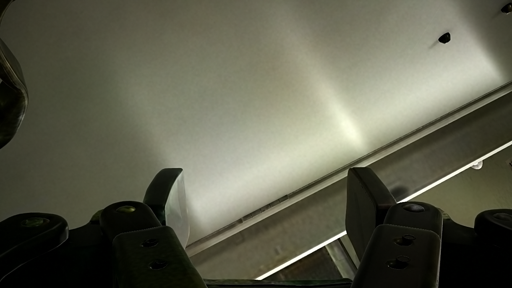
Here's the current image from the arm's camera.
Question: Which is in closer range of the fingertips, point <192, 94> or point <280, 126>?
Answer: point <192, 94>

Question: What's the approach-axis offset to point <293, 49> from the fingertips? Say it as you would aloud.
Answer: two hundred ninety-one millimetres

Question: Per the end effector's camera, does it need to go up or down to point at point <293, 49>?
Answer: up

